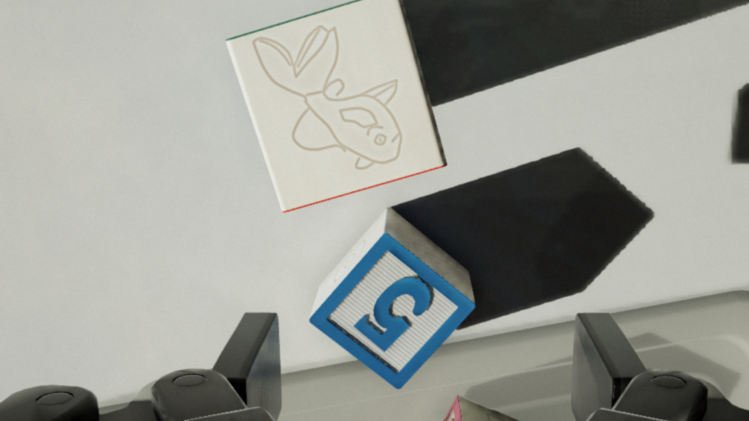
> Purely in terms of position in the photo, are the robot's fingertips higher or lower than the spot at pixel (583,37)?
Lower
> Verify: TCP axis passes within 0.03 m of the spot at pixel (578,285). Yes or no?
No
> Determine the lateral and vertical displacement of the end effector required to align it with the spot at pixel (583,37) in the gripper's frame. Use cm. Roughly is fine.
right by 4 / up by 6
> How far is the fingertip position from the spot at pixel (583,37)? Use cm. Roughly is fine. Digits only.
10
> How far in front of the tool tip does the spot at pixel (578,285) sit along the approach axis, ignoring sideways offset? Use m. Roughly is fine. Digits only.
0.07
